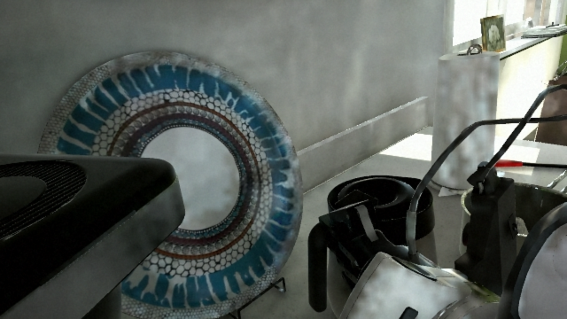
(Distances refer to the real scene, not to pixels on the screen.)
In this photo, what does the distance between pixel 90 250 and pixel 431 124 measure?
1.387m

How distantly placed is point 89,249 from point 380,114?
105.6 cm

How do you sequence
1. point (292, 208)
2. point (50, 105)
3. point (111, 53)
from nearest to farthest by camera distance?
point (50, 105), point (111, 53), point (292, 208)

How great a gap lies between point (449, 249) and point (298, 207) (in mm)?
276

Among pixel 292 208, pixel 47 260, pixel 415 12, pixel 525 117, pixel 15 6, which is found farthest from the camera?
pixel 415 12

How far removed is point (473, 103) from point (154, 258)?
67.4cm

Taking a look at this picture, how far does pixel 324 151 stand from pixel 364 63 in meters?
0.282

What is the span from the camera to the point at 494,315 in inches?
9.22

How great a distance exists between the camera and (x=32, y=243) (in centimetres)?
15.4

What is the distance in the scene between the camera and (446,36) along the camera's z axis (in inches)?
51.55

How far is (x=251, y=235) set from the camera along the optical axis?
63.9cm

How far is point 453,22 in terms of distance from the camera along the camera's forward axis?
4.331 feet

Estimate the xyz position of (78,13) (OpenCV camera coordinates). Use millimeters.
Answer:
(-290, -206, 536)

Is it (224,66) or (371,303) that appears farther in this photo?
(224,66)

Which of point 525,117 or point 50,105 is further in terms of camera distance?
point 50,105

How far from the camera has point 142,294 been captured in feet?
1.707

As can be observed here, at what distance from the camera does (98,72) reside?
55.8cm

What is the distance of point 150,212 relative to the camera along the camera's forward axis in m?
0.203

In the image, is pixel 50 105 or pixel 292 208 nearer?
pixel 50 105

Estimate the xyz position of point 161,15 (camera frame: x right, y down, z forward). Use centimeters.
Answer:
(-19.9, -23.5, 61.9)

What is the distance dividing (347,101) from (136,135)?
23.56 inches

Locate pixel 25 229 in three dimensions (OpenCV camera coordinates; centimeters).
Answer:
(-11.0, 3.0, 16.2)

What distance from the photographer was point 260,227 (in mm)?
654
